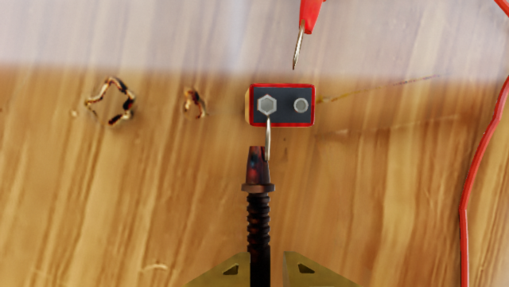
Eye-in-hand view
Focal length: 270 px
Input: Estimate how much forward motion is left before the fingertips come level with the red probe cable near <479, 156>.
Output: 5.4 centimeters
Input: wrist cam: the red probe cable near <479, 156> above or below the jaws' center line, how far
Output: 1.0 centimeters up
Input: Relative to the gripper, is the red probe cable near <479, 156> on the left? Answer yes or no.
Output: No
